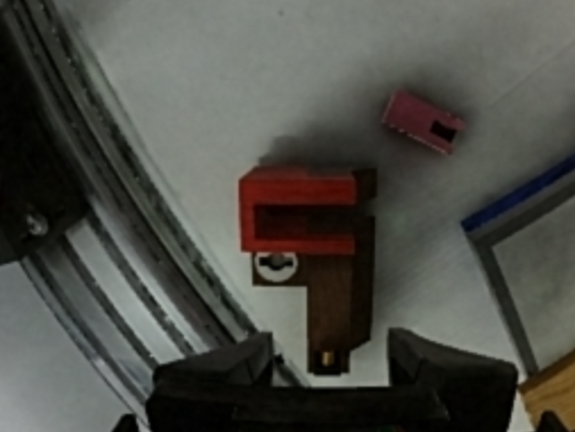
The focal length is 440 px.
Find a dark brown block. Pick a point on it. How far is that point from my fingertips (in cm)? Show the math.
Where the fingertips would meet: at (335, 345), depth: about 17.1 cm
Dark brown block: at (330, 339), depth: about 22.8 cm
Forward = object depth - fingertip depth = 22.8 - 17.1 = 5.7 cm
Right of the fingertips: about -0.2 cm
Down from the fingertips: about 2.2 cm
Distance = sqrt(forward^2 + right^2 + down^2) = sqrt(5.7^2 + (-0.2)^2 + 2.2^2) = 6.1 cm
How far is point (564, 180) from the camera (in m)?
0.19
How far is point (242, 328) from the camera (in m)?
0.29
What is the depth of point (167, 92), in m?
0.25
